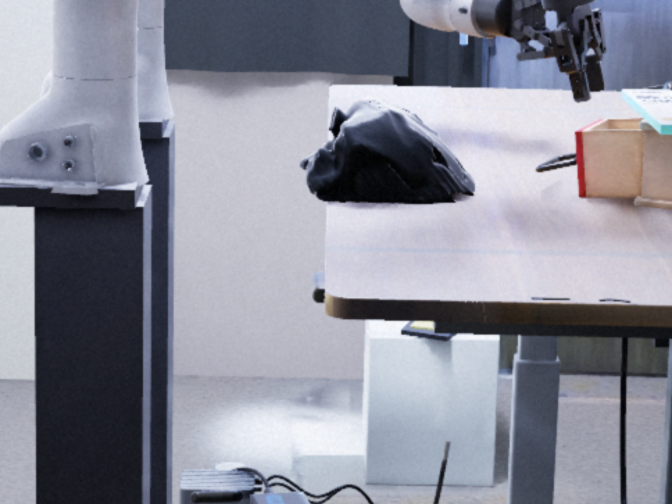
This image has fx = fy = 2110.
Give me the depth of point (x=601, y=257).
roughly 247 centimeters

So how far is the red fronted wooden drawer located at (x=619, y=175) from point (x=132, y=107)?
roughly 64 centimeters

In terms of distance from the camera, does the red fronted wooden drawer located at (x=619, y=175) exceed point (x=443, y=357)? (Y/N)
N

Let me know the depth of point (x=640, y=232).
roughly 260 centimeters

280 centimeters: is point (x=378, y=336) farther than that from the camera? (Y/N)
Y

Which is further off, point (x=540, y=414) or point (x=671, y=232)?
point (x=540, y=414)

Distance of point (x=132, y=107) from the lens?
roughly 270 centimeters

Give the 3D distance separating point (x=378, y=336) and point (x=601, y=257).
roughly 174 centimeters

